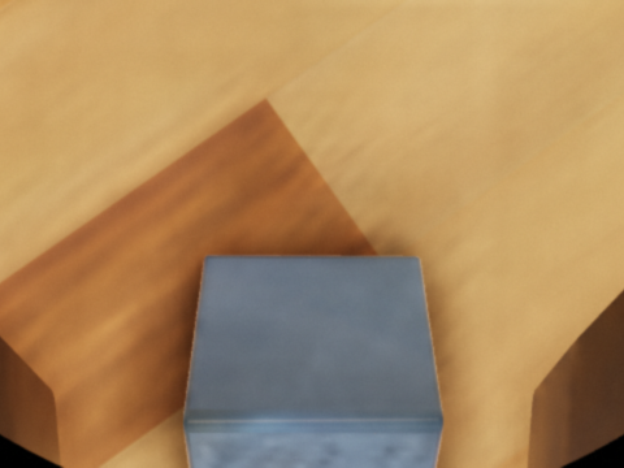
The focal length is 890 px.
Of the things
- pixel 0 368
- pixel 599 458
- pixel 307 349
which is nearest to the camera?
pixel 599 458

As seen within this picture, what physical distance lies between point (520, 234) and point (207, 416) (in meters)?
0.050

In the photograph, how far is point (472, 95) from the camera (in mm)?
123

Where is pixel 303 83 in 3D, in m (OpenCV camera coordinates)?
(-0.001, -0.021, 0.123)

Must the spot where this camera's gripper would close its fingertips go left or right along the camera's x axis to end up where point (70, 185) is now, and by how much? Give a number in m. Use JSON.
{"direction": "left", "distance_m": 0.031}

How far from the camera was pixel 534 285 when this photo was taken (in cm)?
12.1

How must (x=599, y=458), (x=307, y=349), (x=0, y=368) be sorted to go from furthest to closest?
(x=307, y=349) → (x=0, y=368) → (x=599, y=458)

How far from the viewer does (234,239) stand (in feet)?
0.398

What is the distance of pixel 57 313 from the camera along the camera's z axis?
0.120 m

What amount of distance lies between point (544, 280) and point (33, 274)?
0.229 ft

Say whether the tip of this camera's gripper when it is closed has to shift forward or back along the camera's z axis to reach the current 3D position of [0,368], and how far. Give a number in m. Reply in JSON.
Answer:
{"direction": "back", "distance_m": 0.019}

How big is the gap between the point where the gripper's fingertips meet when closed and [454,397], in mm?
26

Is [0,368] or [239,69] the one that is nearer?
[0,368]

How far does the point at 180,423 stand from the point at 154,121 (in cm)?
4.1

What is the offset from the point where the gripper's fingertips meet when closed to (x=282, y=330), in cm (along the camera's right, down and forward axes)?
(-0.1, -1.1, 0.5)

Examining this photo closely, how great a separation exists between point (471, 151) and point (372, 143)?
0.54 inches

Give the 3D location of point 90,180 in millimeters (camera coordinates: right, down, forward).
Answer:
(-30, -7, 122)

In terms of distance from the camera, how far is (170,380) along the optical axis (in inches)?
4.72

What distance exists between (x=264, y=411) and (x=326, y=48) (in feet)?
0.170

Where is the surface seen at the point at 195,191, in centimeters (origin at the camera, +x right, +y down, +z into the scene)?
(-1.6, -0.6, 12.2)

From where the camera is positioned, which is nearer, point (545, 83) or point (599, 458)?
point (599, 458)

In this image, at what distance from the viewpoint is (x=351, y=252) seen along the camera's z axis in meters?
0.121

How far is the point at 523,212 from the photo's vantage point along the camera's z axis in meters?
0.122

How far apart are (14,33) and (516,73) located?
70 millimetres

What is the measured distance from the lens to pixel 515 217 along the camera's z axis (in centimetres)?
12.2

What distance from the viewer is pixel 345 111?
0.123m

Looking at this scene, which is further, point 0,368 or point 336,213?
point 336,213
